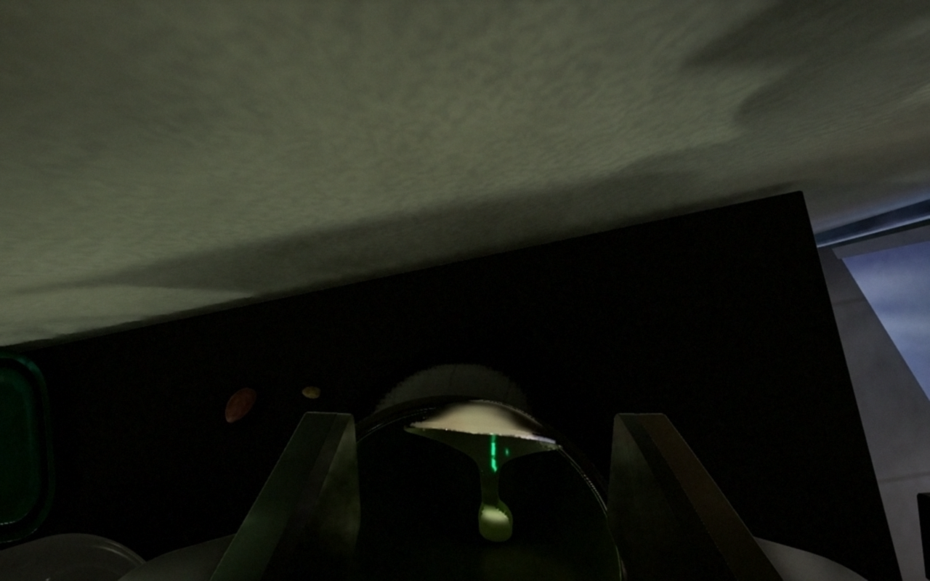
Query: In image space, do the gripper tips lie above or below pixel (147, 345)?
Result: The gripper tips appear below pixel (147, 345) in the picture.
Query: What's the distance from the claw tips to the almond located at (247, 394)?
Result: About 7.4 in from the almond located at (247, 394).
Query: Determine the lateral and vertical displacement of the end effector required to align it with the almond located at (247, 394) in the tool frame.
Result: It's 4.1 in to the left and 2.6 in down.
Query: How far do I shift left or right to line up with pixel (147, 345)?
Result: That's 6.2 in to the left.
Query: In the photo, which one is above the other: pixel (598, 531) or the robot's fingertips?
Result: In the photo, the robot's fingertips are above pixel (598, 531).
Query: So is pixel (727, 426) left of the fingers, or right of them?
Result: The answer is right.
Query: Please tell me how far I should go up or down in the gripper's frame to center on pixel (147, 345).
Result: The TCP, moving up or down in the gripper's own frame to center on pixel (147, 345), needs to go 1.9 in down.
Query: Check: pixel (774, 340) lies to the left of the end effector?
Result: no
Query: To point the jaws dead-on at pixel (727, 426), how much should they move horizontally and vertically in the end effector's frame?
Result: In the gripper's frame, pointing the fingers straight at pixel (727, 426) calls for a shift of 4.3 in to the right and 2.8 in down.
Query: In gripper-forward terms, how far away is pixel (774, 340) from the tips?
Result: 5.3 in more.
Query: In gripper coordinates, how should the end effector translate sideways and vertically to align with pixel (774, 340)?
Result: In the gripper's own frame, pointing the fingers straight at pixel (774, 340) calls for a shift of 5.1 in to the right and 1.4 in down.
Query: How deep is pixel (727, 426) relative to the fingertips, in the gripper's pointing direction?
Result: About 4.9 in.
